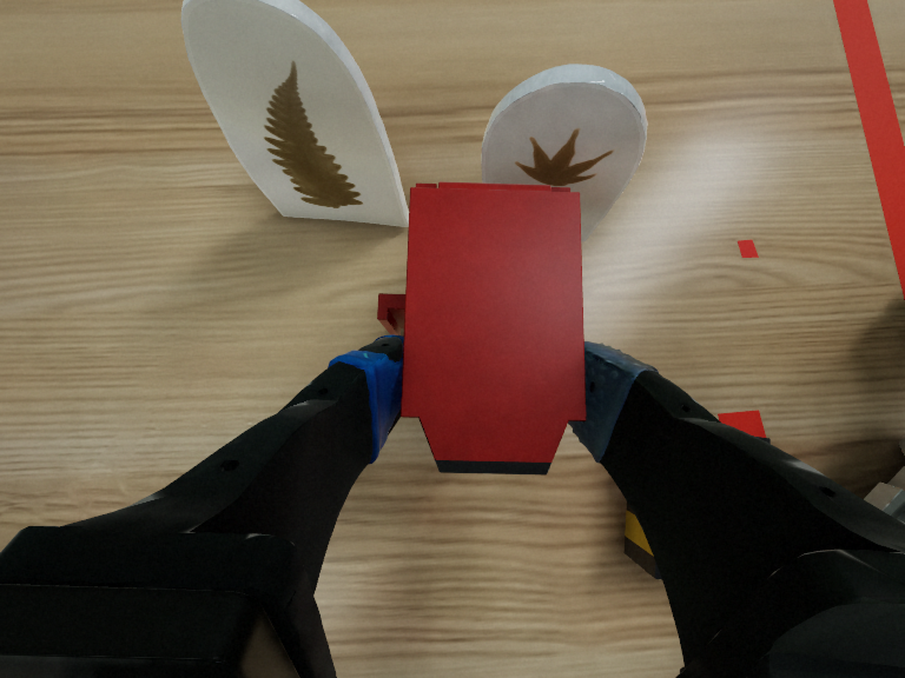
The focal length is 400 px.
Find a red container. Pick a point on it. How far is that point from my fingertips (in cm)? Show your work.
Where the fingertips would meet: at (486, 345), depth ≈ 12.3 cm
Red container: at (503, 320), depth ≈ 10.2 cm
Forward = object depth - fingertip depth = 10.2 - 12.3 = -2.1 cm
Right of the fingertips ≈ 0.3 cm
Down from the fingertips ≈ -0.7 cm
Total distance = sqrt(forward^2 + right^2 + down^2) = sqrt((-2.1)^2 + 0.3^2 + (-0.7)^2) = 2.2 cm
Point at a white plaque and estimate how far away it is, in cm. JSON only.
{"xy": [270, 117], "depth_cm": 13.4}
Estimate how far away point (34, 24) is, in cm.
21.9
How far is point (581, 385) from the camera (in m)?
0.100
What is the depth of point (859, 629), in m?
0.043
